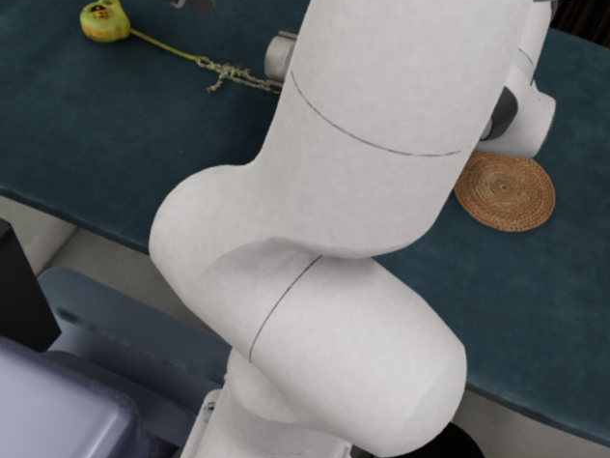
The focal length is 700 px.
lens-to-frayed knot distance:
1074 mm
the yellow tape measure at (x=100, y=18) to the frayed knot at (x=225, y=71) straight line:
201 mm
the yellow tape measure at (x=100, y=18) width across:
67 mm
